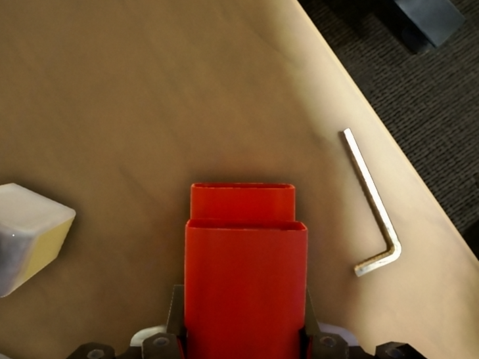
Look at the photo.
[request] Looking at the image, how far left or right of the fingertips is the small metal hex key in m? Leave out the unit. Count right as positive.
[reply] 0.056
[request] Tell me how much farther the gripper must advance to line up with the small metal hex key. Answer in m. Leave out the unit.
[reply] 0.008
